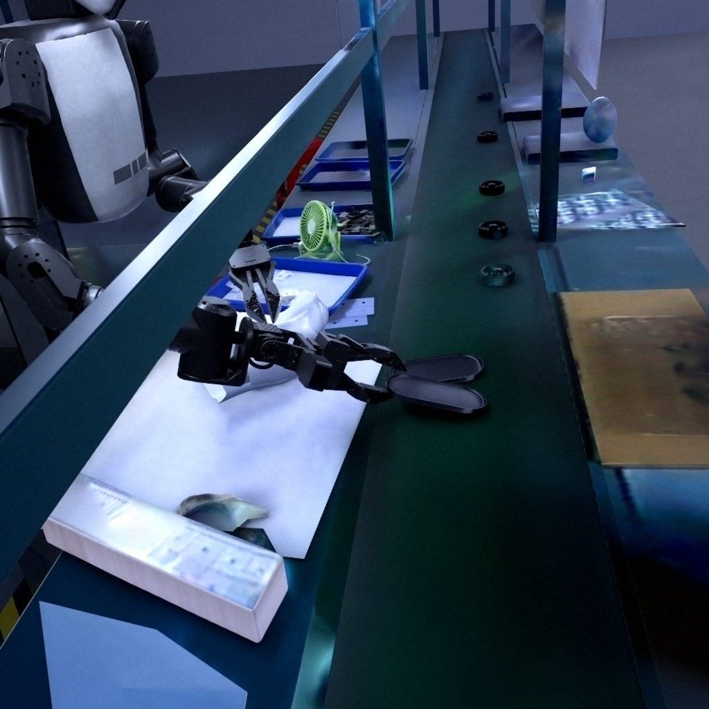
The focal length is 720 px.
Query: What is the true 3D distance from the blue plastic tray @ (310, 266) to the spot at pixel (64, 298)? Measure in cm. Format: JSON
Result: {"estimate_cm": 85.7}
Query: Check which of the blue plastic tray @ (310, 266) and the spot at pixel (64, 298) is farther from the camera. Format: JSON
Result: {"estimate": "blue plastic tray @ (310, 266)"}
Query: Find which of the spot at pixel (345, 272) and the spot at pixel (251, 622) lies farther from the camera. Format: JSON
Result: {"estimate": "spot at pixel (345, 272)"}
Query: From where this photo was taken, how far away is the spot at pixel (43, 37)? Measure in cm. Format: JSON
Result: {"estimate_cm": 113.3}
